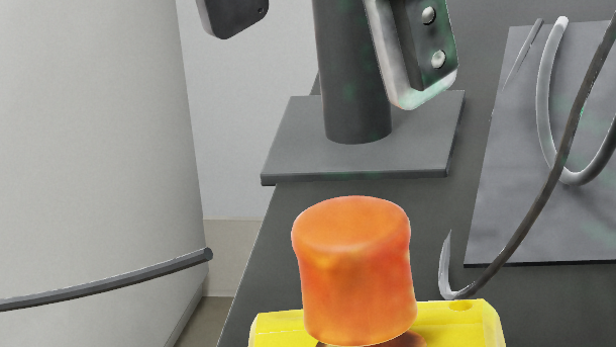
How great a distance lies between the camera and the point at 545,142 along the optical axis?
113.2 centimetres

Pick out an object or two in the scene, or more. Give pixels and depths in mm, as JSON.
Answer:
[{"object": "emergency stop button", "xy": [370, 311], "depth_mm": 850}]

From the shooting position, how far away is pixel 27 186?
239.5 centimetres

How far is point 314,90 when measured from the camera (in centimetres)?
121.8

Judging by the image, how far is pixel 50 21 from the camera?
2450 millimetres

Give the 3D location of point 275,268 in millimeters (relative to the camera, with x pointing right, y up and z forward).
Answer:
(-12, -35, 1061)

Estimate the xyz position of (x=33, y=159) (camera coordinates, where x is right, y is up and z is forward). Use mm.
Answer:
(-232, 12, 2409)

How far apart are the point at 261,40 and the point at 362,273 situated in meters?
1.960

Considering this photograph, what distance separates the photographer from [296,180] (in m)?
1.132

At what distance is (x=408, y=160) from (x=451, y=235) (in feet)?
0.216

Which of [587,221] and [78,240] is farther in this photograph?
[78,240]

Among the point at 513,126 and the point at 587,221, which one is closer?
the point at 587,221

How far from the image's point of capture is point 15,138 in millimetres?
2366

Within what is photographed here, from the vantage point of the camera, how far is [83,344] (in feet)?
8.310

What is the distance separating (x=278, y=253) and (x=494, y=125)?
5.28 inches

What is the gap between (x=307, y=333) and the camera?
88.9cm

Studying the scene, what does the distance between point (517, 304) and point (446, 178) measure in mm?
117

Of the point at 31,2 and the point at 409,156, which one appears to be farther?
the point at 31,2
